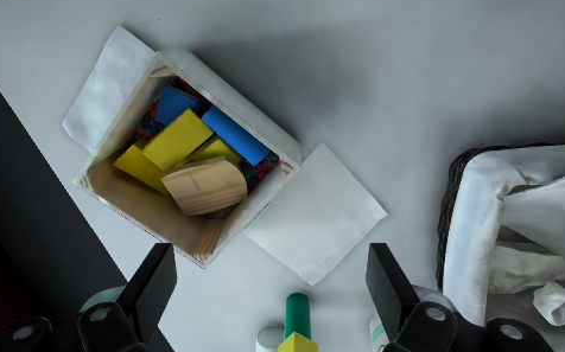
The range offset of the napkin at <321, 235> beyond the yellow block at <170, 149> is 63 millimetres.
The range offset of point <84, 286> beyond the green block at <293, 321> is 401 millimetres.
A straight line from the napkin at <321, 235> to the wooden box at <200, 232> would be 125 millimetres long.
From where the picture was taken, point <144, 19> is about 262 millimetres away.
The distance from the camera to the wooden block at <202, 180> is 283 millimetres.
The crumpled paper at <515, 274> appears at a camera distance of 298 millimetres.
